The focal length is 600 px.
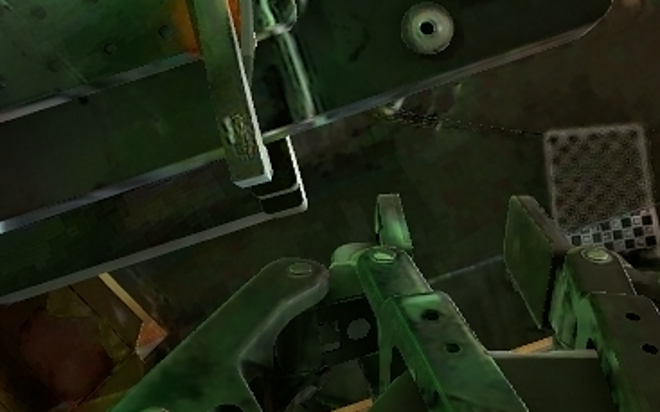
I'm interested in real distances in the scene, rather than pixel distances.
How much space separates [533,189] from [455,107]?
0.727ft

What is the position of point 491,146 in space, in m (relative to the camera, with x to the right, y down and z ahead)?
(0.318, -0.118, 1.172)

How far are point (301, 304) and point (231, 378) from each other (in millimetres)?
27

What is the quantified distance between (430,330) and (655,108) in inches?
49.60

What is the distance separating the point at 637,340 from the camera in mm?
96

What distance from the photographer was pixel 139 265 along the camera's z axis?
46.18 inches

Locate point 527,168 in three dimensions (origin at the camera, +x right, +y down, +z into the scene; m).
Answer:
(0.388, -0.075, 1.167)

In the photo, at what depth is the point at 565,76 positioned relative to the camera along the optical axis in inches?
46.40

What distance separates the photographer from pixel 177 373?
96mm

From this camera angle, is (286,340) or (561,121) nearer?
(286,340)

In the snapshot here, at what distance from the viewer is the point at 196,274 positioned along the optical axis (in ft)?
3.834

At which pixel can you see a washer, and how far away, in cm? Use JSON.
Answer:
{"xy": [427, 42], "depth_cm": 27.5}

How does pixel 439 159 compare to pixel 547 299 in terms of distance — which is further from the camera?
pixel 439 159

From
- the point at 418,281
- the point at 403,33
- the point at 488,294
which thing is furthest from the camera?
the point at 488,294

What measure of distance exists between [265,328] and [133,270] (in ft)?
3.708

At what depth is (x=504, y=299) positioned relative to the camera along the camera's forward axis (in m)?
1.149

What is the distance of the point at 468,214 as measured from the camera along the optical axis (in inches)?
45.80

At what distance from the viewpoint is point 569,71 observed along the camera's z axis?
1.179 metres
